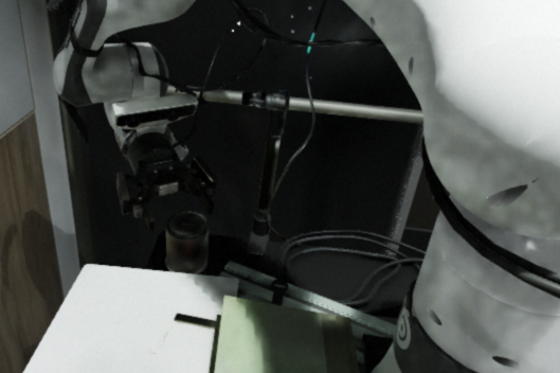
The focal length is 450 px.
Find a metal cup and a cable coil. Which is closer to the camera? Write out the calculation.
Metal cup: at (184, 237), depth ≈ 60.6 cm
Cable coil: at (287, 248), depth ≈ 68.3 cm
Comparison: 60.6 < 68.3
Closer: metal cup
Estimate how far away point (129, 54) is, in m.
0.734
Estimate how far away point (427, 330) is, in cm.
33.9
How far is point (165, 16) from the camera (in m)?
0.590
